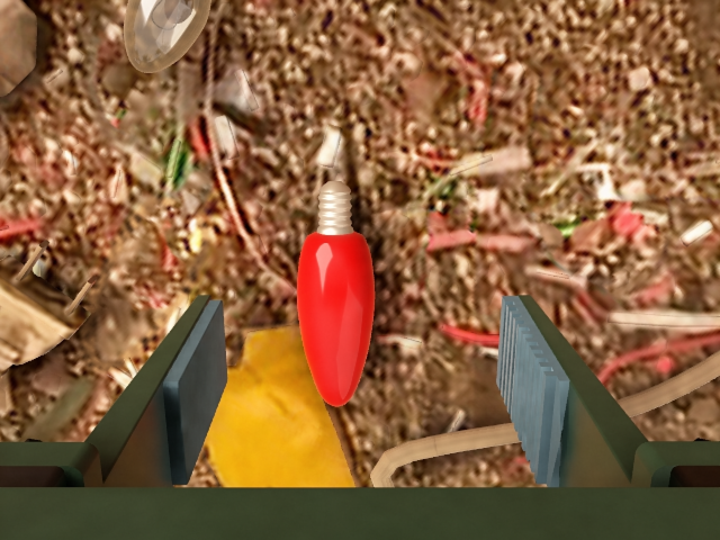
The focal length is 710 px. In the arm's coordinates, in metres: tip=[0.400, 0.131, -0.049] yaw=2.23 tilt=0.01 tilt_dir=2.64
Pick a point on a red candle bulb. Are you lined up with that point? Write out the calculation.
Red candle bulb: at (340, 357)
Going straight down, the gripper lands at: (362, 295)
Error right in the image ≈ -0.006 m
Error up in the image ≈ -0.018 m
Image right, in the arm's axes = (cos(yaw), sin(yaw)) = (cos(2.23), sin(2.23)) = (-0.612, 0.790)
Image up, in the arm's axes = (-sin(yaw), cos(yaw)) = (-0.790, -0.612)
Move = error right × image right + error up × image up = -0.006 × (-0.612, 0.790) + (-0.018) × (-0.790, -0.612) = (0.018, 0.006) m
Target = tip + move = (0.400, 0.131) + (0.018, 0.006) = (0.418, 0.137) m
Length of the move = √(0.018² + 0.006²) = 0.019 m
Lined up (within 0.02 m)? 0.019 < 0.02, so yes
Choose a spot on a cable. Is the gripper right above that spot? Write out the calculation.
Cable: at (394, 456)
Going straight down, the gripper lands at: (362, 295)
Error right in the image ≈ 0.011 m
Error up in the image ≈ -0.059 m
Image right, in the arm's axes = (cos(yaw), sin(yaw)) = (cos(2.23), sin(2.23)) = (-0.612, 0.790)
Image up, in the arm's axes = (-sin(yaw), cos(yaw)) = (-0.790, -0.612)
Move = error right × image right + error up × image up = 0.011 × (-0.612, 0.790) + (-0.059) × (-0.790, -0.612) = (0.040, 0.045) m
Target = tip + move = (0.400, 0.131) + (0.040, 0.045) = (0.440, 0.176) m
Length of the move = √(0.040² + 0.045²) = 0.060 m
Lined up (within 0.02 m)? 0.060 ≥ 0.02, so no
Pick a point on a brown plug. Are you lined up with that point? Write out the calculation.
Brown plug: at (42, 324)
Going straight down, the gripper lands at: (362, 295)
Error right in the image ≈ -0.099 m
Error up in the image ≈ -0.012 m
Image right, in the arm's axes = (cos(yaw), sin(yaw)) = (cos(2.23), sin(2.23)) = (-0.612, 0.790)
Image up, in the arm's axes = (-sin(yaw), cos(yaw)) = (-0.790, -0.612)
Move = error right × image right + error up × image up = -0.099 × (-0.612, 0.790) + (-0.012) × (-0.790, -0.612) = (0.070, -0.071) m
Target = tip + move = (0.400, 0.131) + (0.070, -0.071) = (0.470, 0.060) m
Length of the move = √(0.070² + (-0.071)²) = 0.100 m
Lined up (within 0.02 m)? 0.100 ≥ 0.02, so no
